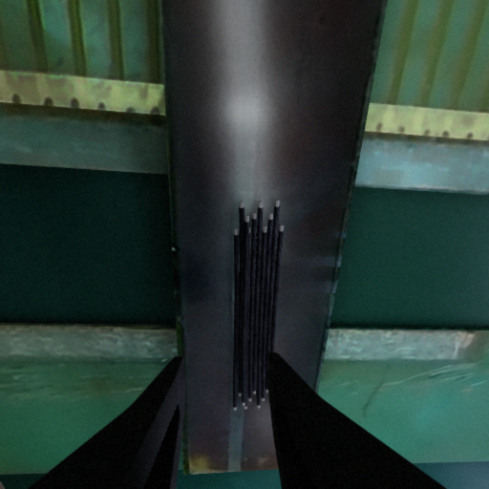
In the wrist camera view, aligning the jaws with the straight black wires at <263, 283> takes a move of 16 millimeters to the right and 18 millimeters up.
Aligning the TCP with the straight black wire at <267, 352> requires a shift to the right.
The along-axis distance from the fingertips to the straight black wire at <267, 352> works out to 30 millimeters.
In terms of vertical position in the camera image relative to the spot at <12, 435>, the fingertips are further up.
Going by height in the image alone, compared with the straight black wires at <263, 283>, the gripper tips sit lower.
